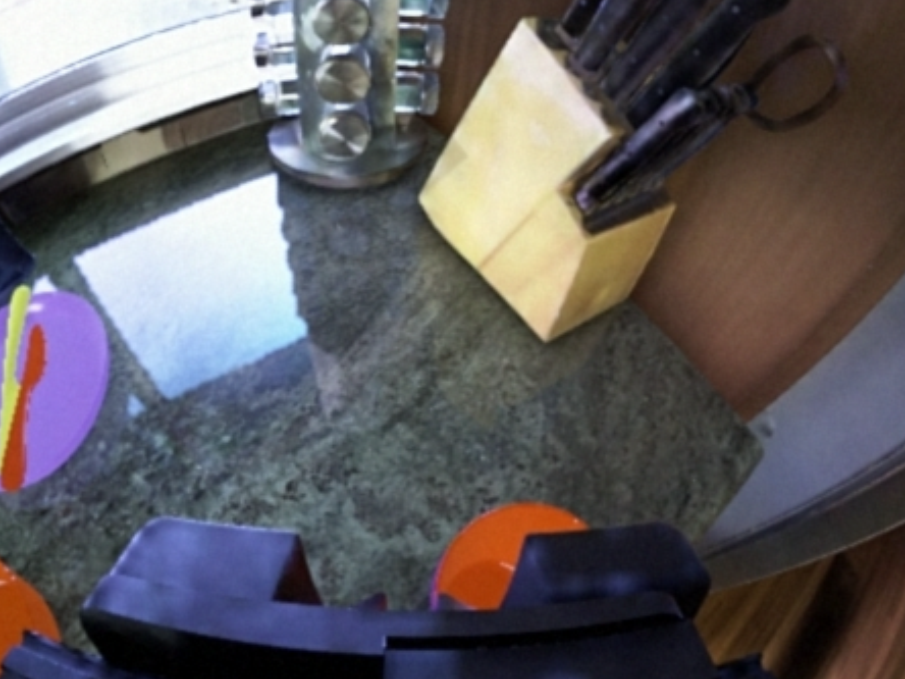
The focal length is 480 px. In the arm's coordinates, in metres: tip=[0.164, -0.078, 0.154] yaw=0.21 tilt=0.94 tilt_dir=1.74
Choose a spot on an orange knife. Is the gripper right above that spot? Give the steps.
Orange knife: at (35, 355)
Spot straight below the gripper: (397, 615)
Gap right in the picture ≈ -0.311 m
Gap up in the picture ≈ 0.155 m
Picture right, in the arm's axes = (cos(yaw), sin(yaw)) = (cos(0.21), sin(0.21)) = (0.978, 0.208)
Picture up, in the arm's axes = (-sin(yaw), cos(yaw)) = (-0.208, 0.978)
Move = gap right × picture right + gap up × picture up = -0.311 × (0.978, 0.208) + 0.155 × (-0.208, 0.978) = (-0.336, 0.087) m
New position = tip + move = (0.164, -0.078) + (-0.336, 0.087) = (-0.172, 0.009) m
Distance to move = √((-0.336)² + 0.087²) = 0.347 m
Lined up (within 0.02 m)? 0.347 ≥ 0.02, so no
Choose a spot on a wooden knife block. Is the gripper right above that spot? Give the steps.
Wooden knife block: at (581, 151)
Spot straight below the gripper: (397, 615)
Gap right in the picture ≈ 0.093 m
Gap up in the picture ≈ 0.219 m
Picture right, in the arm's axes = (cos(yaw), sin(yaw)) = (cos(0.21), sin(0.21)) = (0.978, 0.208)
Picture up, in the arm's axes = (-sin(yaw), cos(yaw)) = (-0.208, 0.978)
Move = gap right × picture right + gap up × picture up = 0.093 × (0.978, 0.208) + 0.219 × (-0.208, 0.978) = (0.045, 0.234) m
New position = tip + move = (0.164, -0.078) + (0.045, 0.234) = (0.209, 0.156) m
Distance to move = √(0.045² + 0.234²) = 0.238 m
Lined up (within 0.02 m)? 0.238 ≥ 0.02, so no
